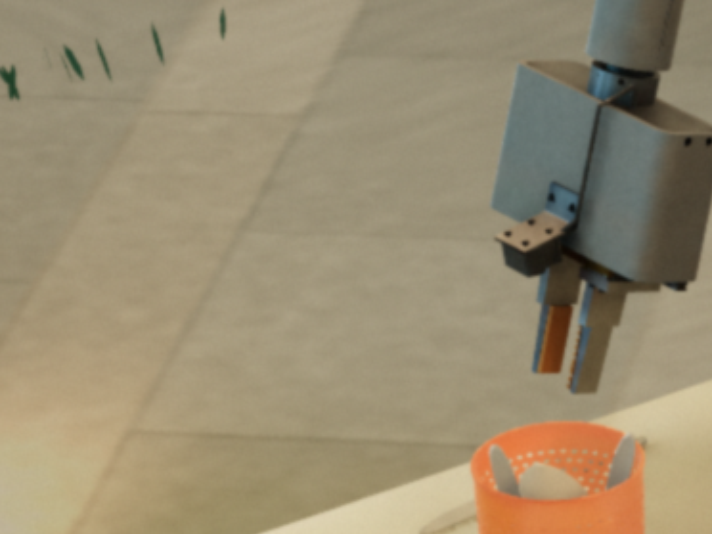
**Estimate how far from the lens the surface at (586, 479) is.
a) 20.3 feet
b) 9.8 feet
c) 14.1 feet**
b) 9.8 feet

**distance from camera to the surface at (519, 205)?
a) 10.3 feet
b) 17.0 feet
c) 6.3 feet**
a) 10.3 feet

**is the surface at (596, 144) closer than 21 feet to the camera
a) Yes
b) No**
a) Yes

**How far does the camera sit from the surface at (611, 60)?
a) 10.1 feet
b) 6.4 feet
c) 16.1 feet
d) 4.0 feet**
a) 10.1 feet

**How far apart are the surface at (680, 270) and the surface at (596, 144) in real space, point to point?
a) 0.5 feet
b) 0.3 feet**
b) 0.3 feet

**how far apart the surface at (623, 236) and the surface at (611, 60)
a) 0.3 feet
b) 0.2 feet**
a) 0.3 feet

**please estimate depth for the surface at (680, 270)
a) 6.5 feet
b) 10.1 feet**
b) 10.1 feet

